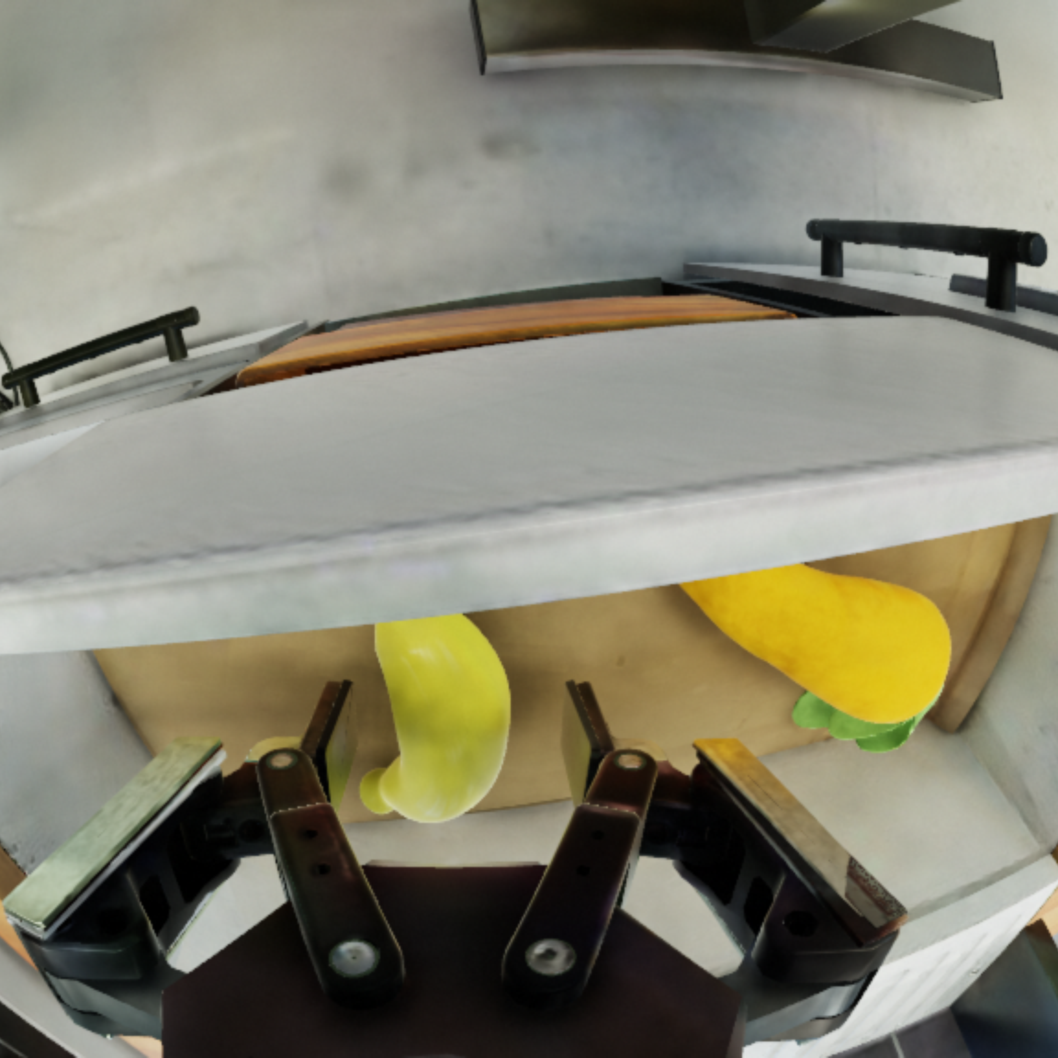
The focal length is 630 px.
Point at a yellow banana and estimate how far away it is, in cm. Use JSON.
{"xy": [427, 783], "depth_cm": 15.7}
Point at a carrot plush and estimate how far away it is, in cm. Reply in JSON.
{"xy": [831, 647], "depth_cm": 14.3}
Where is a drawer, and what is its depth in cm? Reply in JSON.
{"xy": [56, 403], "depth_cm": 43.2}
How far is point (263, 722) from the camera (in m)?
0.194
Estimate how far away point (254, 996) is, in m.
0.066
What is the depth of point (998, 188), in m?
0.506
